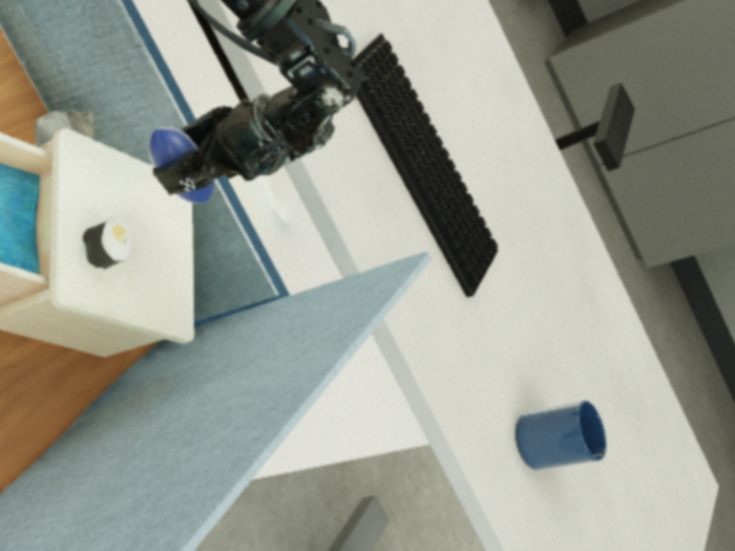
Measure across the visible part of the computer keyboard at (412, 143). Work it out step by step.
Physical span ~ 35.6 cm
Opposite edges: (361, 48), (484, 277)
Apparent span = sqrt((484 - 361)**2 + (277 - 48)**2) = 260 px
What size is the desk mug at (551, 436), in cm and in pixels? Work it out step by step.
Physical span ~ 12.2 cm
Opposite edges: (516, 443), (604, 428)
Apparent span = sqrt((604 - 516)**2 + (443 - 428)**2) = 89 px
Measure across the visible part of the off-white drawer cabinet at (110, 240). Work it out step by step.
Physical span ~ 17.6 cm
Opposite edges: (81, 351), (132, 157)
Apparent span = sqrt((132 - 81)**2 + (351 - 157)**2) = 201 px
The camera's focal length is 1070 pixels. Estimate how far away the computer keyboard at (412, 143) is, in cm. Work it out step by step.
Depth = focal length * physical span / apparent span = 1070 * 35.6 / 260 = 146.5 cm
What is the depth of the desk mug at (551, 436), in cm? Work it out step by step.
Depth = focal length * physical span / apparent span = 1070 * 12.2 / 89 = 146.7 cm
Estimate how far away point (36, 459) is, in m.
0.898
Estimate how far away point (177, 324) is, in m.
0.915
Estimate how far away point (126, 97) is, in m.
0.989
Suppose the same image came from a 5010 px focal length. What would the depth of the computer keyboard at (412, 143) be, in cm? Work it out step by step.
Depth = focal length * physical span / apparent span = 5010 * 35.6 / 260 = 686.0 cm
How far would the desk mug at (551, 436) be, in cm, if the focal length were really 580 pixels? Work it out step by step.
Depth = focal length * physical span / apparent span = 580 * 12.2 / 89 = 79.5 cm
